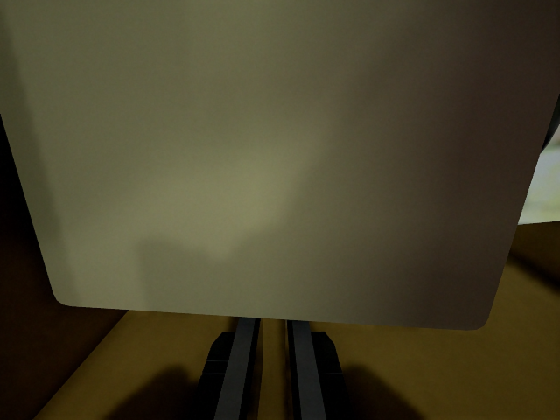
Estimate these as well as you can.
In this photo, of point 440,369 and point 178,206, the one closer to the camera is point 178,206.
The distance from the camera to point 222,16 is 55 millimetres.
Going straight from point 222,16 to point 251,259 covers 55 millimetres.
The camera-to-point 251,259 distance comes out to 73 millimetres.
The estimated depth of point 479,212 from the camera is 64 millimetres.
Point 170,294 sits 78 millimetres from the camera.
